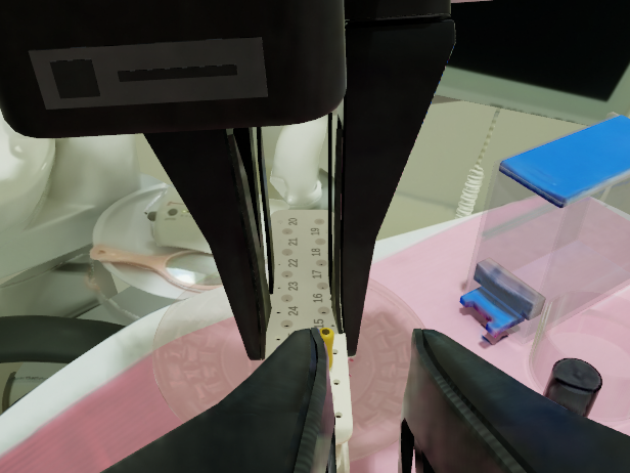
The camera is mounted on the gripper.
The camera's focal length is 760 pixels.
The clear blue-lidded dispenser box at (x=603, y=226) and the surface at (x=342, y=153) sit about 24 cm from each other.
Of the two, the clear blue-lidded dispenser box at (x=603, y=226) and the surface at (x=342, y=153), the one nearest the camera is the surface at (x=342, y=153).
The camera sees the surface at (x=597, y=373) at a depth of 29 cm.
When the surface at (x=558, y=469) and the surface at (x=214, y=176) are compared by distance to the camera, the closer is the surface at (x=558, y=469).
Looking through the camera, the surface at (x=385, y=95) is about 15 cm away.
The surface at (x=328, y=28) lies at roughly 8 cm from the camera.
